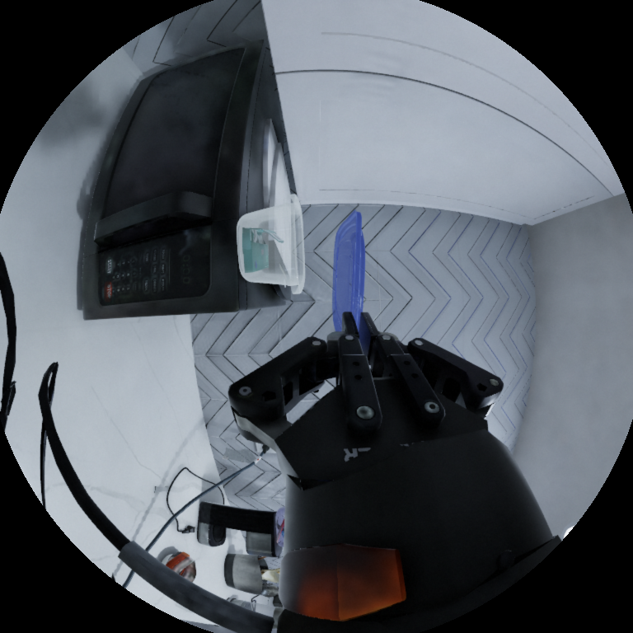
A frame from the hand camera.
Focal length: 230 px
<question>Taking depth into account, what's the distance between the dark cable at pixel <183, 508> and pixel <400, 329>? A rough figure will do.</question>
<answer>77 cm</answer>
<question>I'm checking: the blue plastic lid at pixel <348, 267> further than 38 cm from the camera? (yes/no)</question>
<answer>no</answer>
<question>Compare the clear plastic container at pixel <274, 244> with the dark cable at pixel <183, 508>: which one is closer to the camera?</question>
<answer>the clear plastic container</answer>
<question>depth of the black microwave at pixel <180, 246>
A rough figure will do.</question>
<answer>23 cm</answer>
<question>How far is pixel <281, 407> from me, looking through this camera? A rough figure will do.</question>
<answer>8 cm</answer>
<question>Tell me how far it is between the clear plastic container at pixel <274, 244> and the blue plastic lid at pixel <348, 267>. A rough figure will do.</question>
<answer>8 cm</answer>
